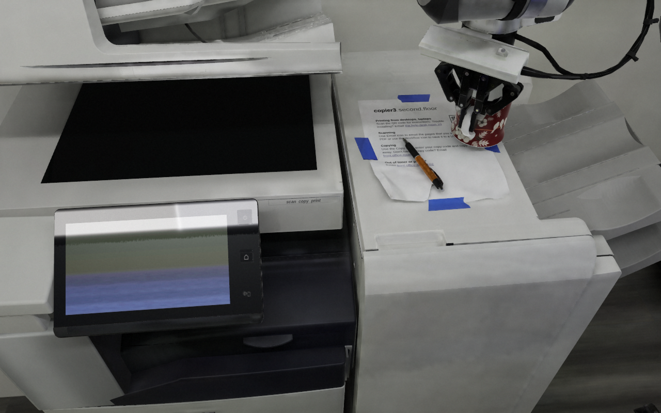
Need the closer of the spot at pixel <109, 114> and the spot at pixel <370, 37> to the camera. Tell me briefly.
=> Going with the spot at pixel <109, 114>.
How far is it from the orange pen near <423, 166> over to the spot at pixel <266, 357>? Tell me briefly.
=> roughly 425 mm
Is the orange pen near <423, 166> less than 630 mm from the camera? Return a boolean.
=> false
How far is the spot at pixel <370, 37> away from the spot at pixel <514, 263>? Tell me briefly.
=> 767 mm or so.
Any idea how far the spot at pixel <540, 162> is from the spot at pixel <363, 259>? Tell me briefly.
=> It comes to 452 mm.
How far off is the spot at pixel <266, 357> from whoever took this picture? Tell me briefly.
=> Estimated at 932 mm.
What distance is the spot at pixel <363, 259> from the camera at? Tell me briefly.
=> That's 770 mm.
